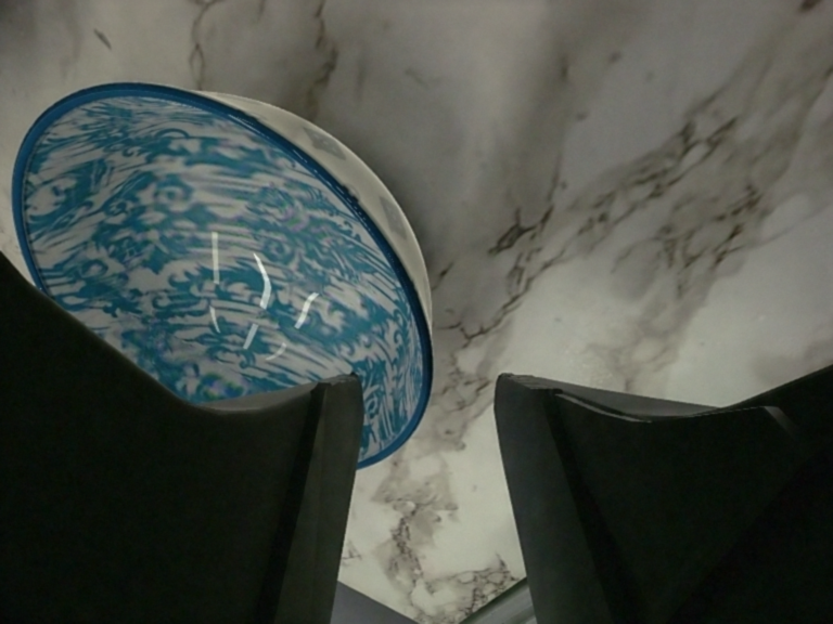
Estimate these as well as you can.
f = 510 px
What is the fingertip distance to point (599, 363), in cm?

8.3 cm

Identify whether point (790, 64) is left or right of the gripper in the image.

Right

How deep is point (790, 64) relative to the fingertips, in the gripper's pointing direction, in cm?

3.9 cm

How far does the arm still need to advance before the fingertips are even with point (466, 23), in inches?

2.4 in

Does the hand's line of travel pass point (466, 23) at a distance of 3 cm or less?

Nope

